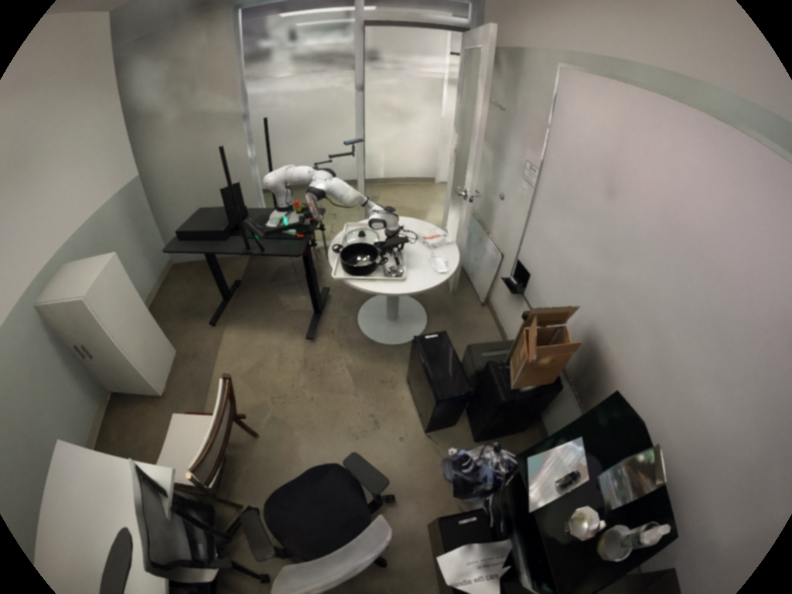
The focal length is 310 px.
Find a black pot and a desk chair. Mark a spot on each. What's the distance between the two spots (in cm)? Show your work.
Black pot: at (346, 255), depth ≈ 199.4 cm
Desk chair: at (199, 555), depth ≈ 80.1 cm
Offset across the image ≈ 146.0 cm
Depth offset = 199.4 − 80.1 = 119.3 cm
Distance = √(offset across the image² + depth offset²) = √(146.0² + 119.3²) = 188.5 cm
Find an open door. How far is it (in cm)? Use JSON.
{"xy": [462, 165], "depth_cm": 242.6}
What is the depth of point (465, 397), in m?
1.612
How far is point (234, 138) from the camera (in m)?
2.350
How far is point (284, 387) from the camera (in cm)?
208.7
